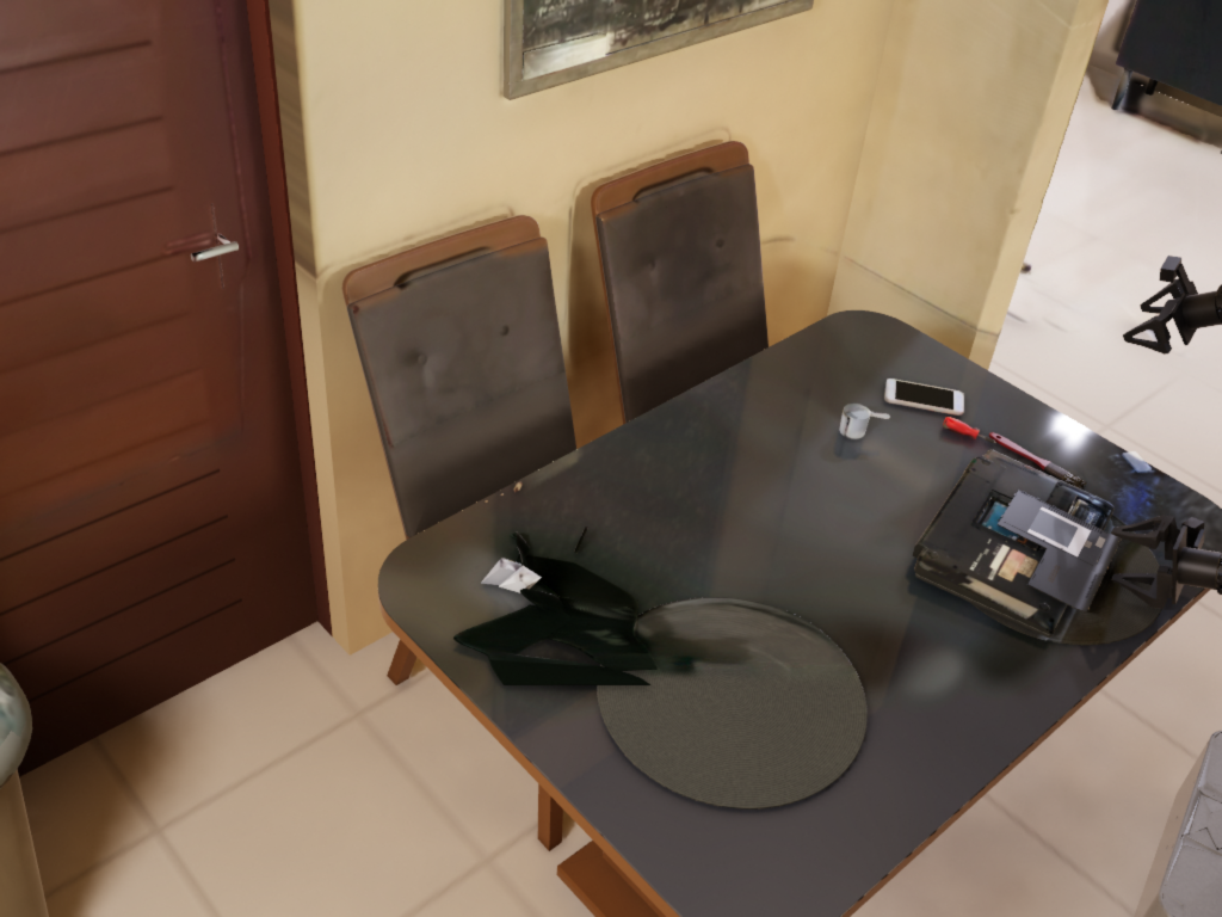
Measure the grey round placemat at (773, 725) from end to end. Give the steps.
Actual size ~ 32.1 cm
Edge pixels: (650, 655), (848, 767)
Size in the image = sqrt((848 - 650)**2 + (767 - 655)**2) = 227 px
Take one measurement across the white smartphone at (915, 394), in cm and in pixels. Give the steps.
Actual size ~ 14.6 cm
Edge pixels: (885, 389), (964, 404)
Size in the image = sqrt((964 - 885)**2 + (404 - 389)**2) = 80 px
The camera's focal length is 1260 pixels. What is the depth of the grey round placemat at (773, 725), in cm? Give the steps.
Distance = focal length * actual size / size in the image = 1260 * 32.1 / 227 = 178.2 cm
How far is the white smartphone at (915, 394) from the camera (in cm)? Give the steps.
Distance = focal length * actual size / size in the image = 1260 * 14.6 / 80 = 229.9 cm
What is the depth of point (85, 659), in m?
2.441
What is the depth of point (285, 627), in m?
2.790
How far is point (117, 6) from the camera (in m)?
1.821
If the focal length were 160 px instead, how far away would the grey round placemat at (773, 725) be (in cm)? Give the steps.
Distance = focal length * actual size / size in the image = 160 * 32.1 / 227 = 22.6 cm
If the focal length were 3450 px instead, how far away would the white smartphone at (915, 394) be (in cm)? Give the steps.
Distance = focal length * actual size / size in the image = 3450 * 14.6 / 80 = 629.6 cm
